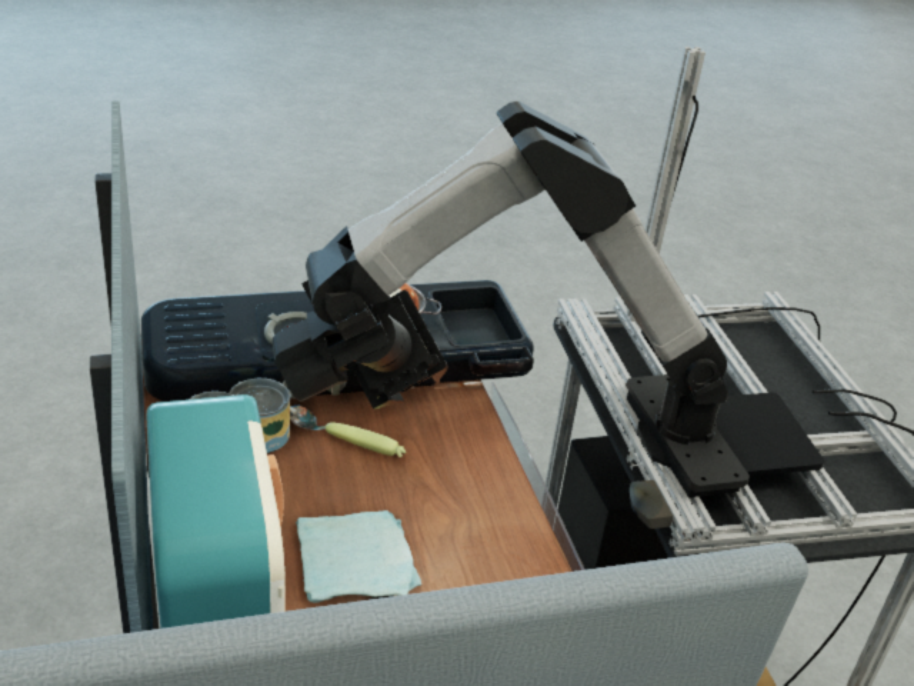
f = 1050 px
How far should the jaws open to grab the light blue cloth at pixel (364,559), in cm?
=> 10.5 cm.
